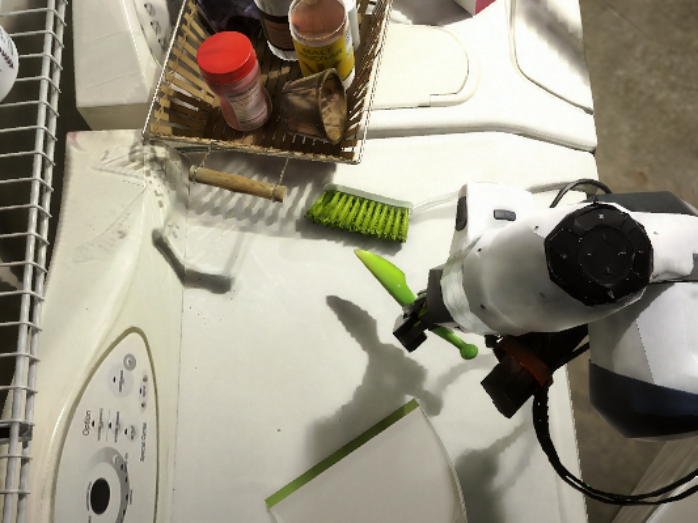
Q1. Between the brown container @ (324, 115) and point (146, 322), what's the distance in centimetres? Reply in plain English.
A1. The distance separating the brown container @ (324, 115) and point (146, 322) is roughly 34.2 cm.

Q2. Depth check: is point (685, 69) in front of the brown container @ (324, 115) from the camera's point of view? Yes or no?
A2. No

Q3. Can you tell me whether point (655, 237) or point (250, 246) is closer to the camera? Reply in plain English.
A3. In the comparison between point (655, 237) and point (250, 246), the closer to the camera is point (655, 237).

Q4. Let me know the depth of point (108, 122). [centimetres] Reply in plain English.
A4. The distance from the camera to point (108, 122) is 95.5 cm.

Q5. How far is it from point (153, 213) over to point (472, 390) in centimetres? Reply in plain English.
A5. The distance separating point (153, 213) and point (472, 390) is roughly 43.3 cm.

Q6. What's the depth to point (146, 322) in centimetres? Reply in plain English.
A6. Point (146, 322) has a depth from the camera of 83.8 cm.

